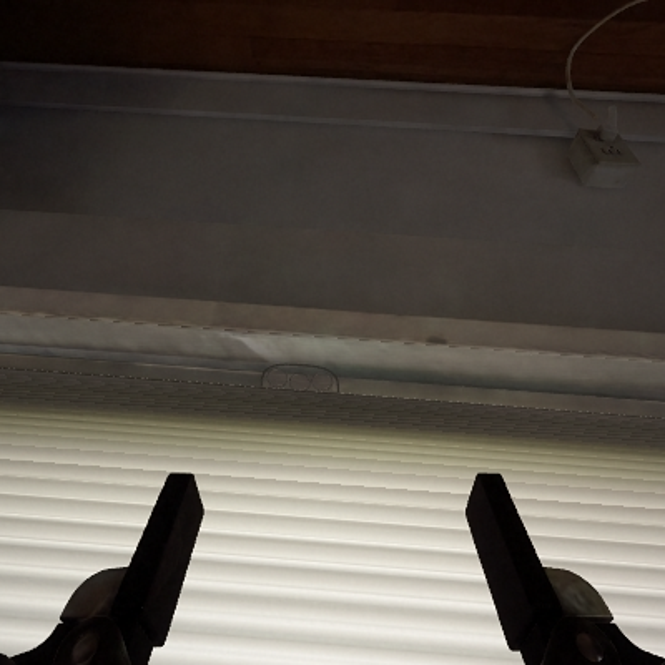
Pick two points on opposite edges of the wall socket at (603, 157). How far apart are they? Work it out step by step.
Physical size ≈ 7.6 cm
Edges: (600, 187), (606, 141)
Apparent size = √((606 - 600)² + (187 - 141)²) = 46 px
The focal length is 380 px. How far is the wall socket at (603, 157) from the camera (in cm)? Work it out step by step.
Depth = focal length × physical size / apparent size = 380 × 7.6 / 46 = 62.8 cm
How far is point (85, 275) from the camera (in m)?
0.348
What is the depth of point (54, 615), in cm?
18.6
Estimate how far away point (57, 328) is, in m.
0.275
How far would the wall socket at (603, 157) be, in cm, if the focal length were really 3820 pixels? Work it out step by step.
Depth = focal length × physical size / apparent size = 3820 × 7.6 / 46 = 631.1 cm
